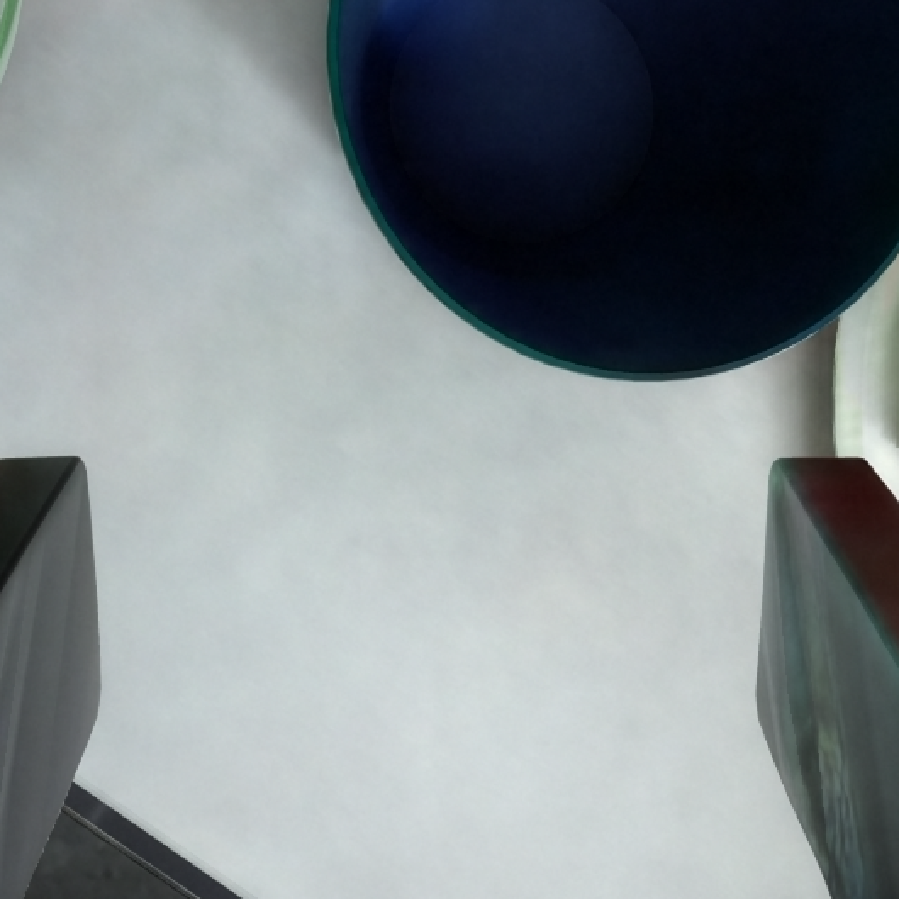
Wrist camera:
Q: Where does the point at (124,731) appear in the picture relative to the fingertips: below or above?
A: Below.
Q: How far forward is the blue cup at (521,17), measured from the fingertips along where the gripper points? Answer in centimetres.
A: 14.6 cm.
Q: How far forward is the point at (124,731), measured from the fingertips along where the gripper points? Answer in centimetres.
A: 11.7 cm.
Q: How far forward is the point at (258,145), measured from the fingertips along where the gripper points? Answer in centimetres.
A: 14.3 cm.
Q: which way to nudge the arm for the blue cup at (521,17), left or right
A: Right.
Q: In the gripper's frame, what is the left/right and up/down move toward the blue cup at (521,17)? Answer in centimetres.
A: Right 1.6 cm, up 2.9 cm.
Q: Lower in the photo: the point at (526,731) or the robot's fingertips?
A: The point at (526,731).
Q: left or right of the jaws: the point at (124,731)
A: Left.
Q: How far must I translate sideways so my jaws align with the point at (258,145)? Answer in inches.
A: Left 1.1 in.
